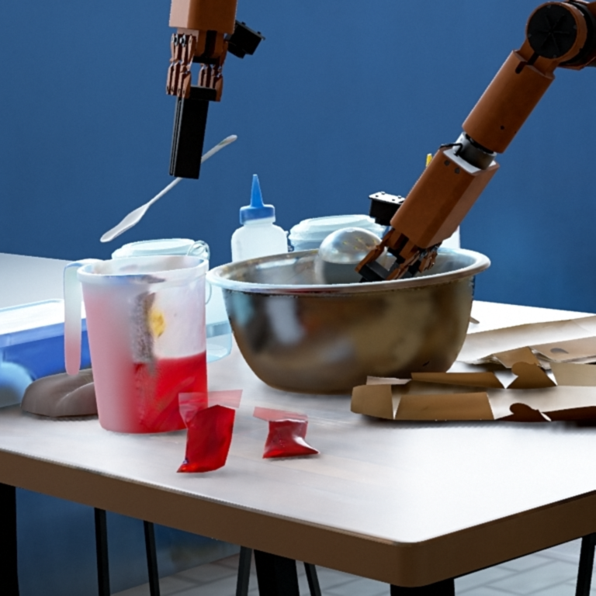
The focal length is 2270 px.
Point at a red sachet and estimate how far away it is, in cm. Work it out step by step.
Location: (215, 429)
Edge pixels: (208, 471), (210, 391)
Apparent size = sqrt((210 - 208)^2 + (471 - 391)^2) = 80 px
Real size ≈ 6.3 cm
Distance = focal length * real size / apparent size = 2270 * 6.3 / 80 = 178.8 cm
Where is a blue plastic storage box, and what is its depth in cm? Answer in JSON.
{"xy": [1, 378], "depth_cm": 203.9}
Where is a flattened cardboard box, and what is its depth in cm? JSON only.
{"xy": [431, 396], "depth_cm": 187.3}
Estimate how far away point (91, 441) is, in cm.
188.5
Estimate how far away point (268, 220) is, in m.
2.21
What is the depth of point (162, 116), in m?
3.66
